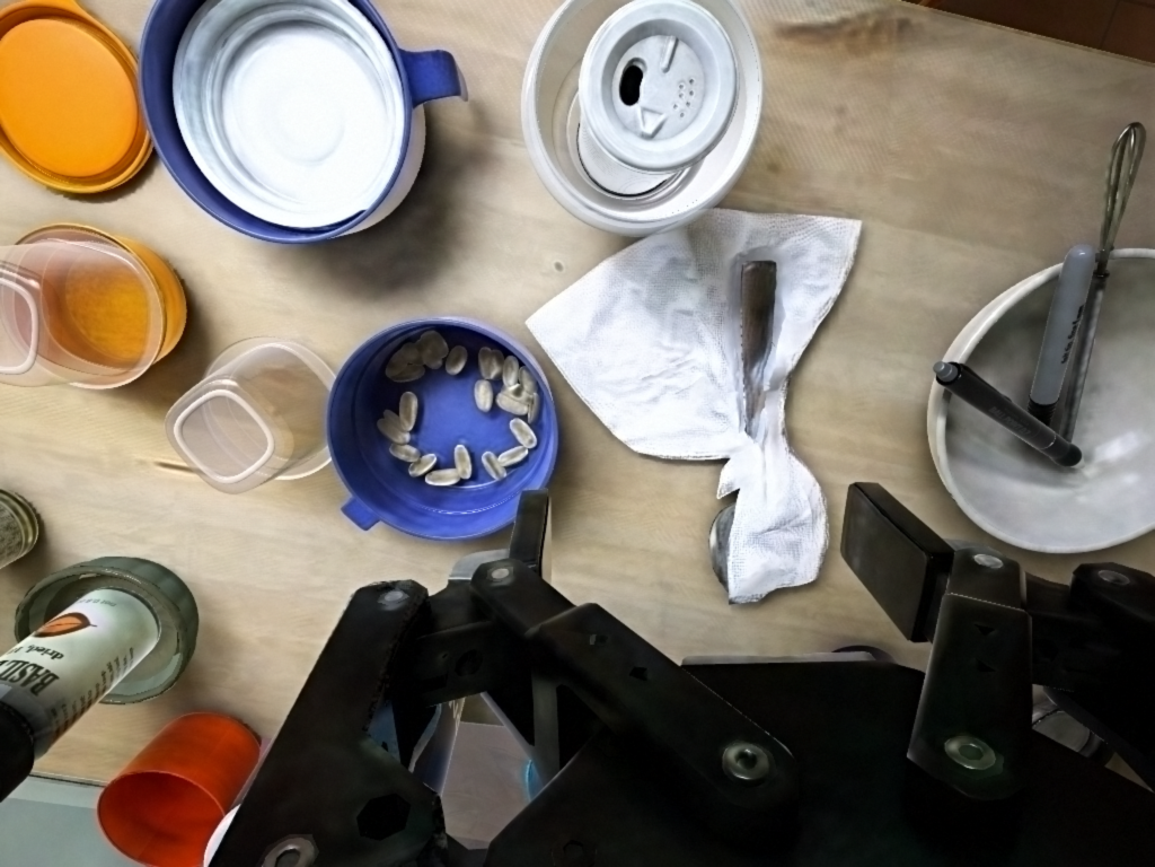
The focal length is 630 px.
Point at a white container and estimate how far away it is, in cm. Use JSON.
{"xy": [652, 93], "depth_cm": 19.3}
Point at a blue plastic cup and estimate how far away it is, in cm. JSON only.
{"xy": [377, 483], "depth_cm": 31.6}
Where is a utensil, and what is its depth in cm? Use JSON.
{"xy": [752, 351], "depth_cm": 31.5}
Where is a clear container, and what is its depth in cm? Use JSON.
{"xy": [259, 406], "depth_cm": 27.0}
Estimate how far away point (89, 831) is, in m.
0.403
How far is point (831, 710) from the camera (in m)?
0.087
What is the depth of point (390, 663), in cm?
9.5
